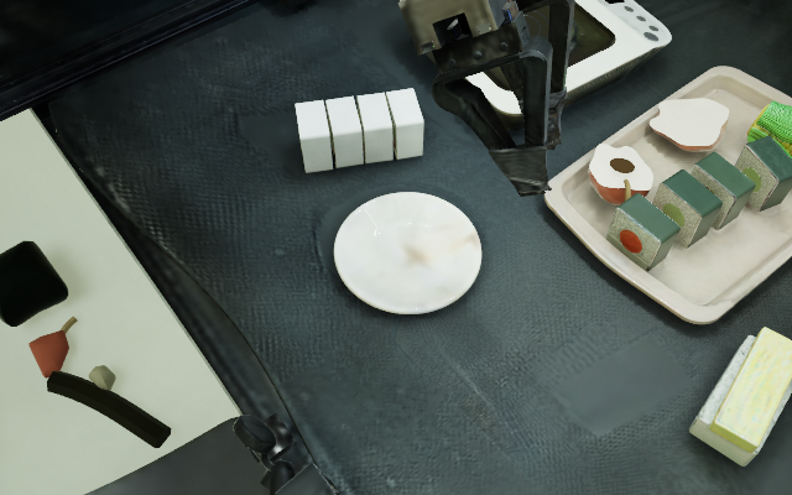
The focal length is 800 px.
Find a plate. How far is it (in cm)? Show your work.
Pixel: (379, 264)
Endpoints: (334, 253), (481, 253)
Span in pixels = 481 - 334 = 147 px
Physical span: about 9.9 cm
Depth = focal length * physical span / span in pixels = 800 * 9.9 / 147 = 53.9 cm
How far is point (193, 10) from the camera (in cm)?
67.6
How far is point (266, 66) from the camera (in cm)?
66.2
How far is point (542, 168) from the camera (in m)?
0.37
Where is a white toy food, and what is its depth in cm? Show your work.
Pixel: (610, 175)
Endpoints: (589, 172), (653, 179)
Span in pixels = sqrt((653 - 589)^2 + (179 - 172)^2) = 64 px
Physical span: about 4.5 cm
Depth = focal length * physical span / span in pixels = 800 * 4.5 / 64 = 56.2 cm
